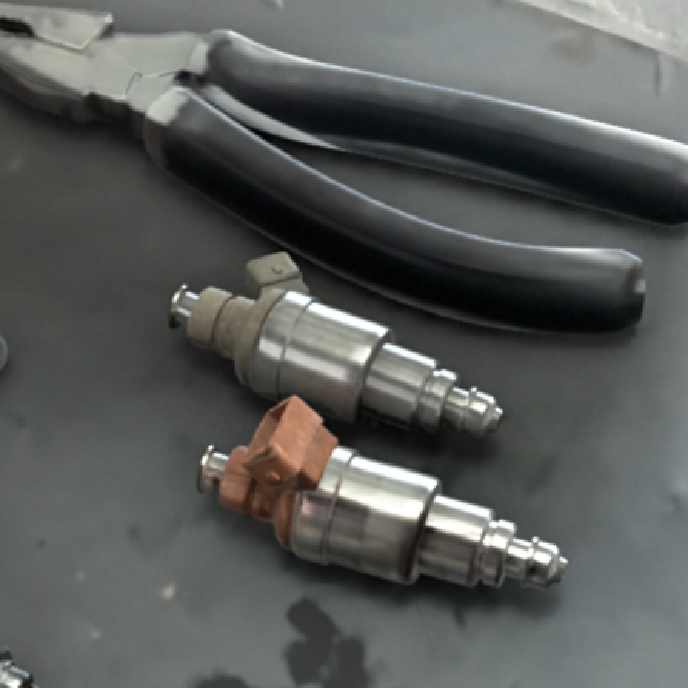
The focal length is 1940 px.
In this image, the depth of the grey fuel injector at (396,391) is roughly 41.5 centimeters.
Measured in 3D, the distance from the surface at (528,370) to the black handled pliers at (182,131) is 10.1 centimeters.
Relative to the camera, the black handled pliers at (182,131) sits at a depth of 46.4 centimeters.
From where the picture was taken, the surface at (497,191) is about 47.7 centimeters away.
